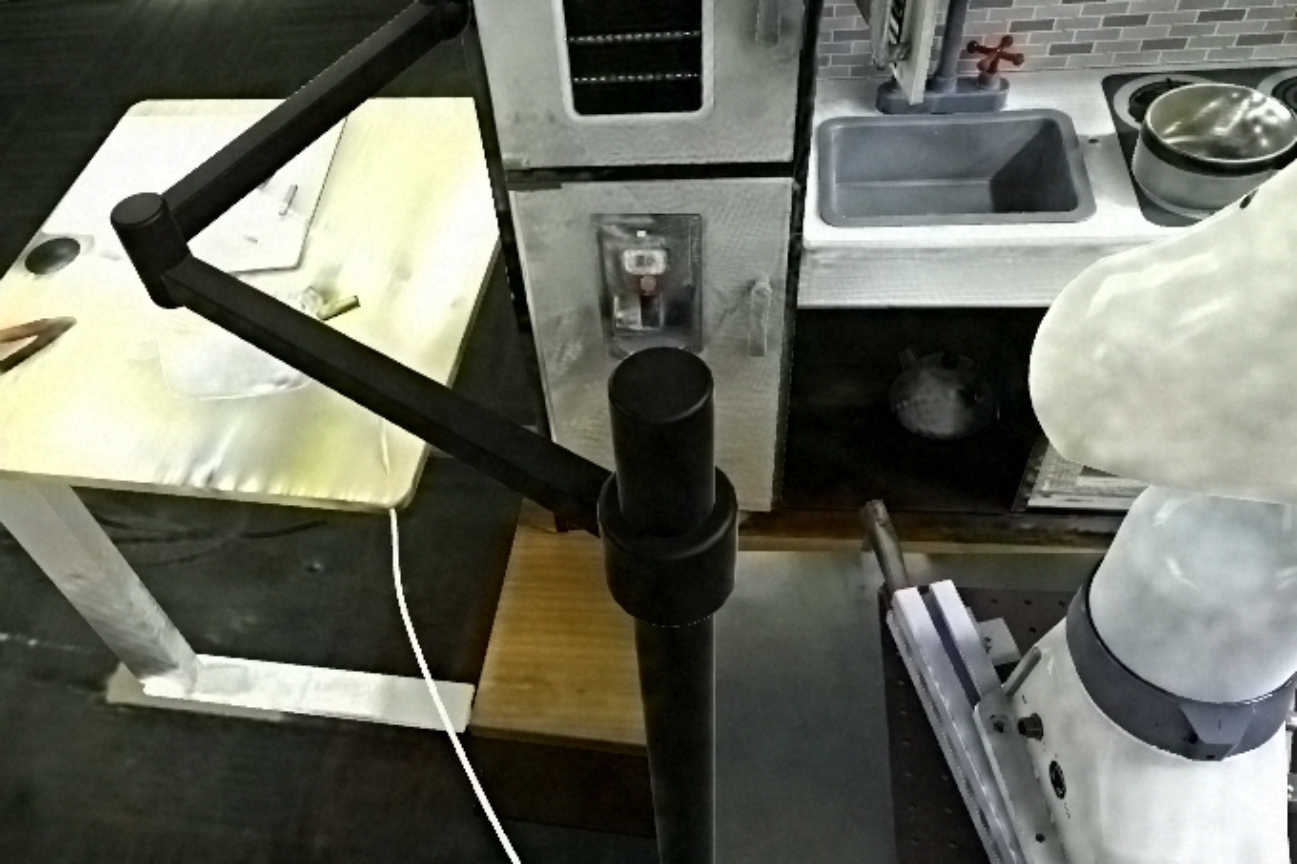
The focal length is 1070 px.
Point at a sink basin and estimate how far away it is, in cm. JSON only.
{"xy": [1021, 144], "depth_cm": 113.5}
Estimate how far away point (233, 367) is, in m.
1.179
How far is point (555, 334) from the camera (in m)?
1.215
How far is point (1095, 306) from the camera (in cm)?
46.0
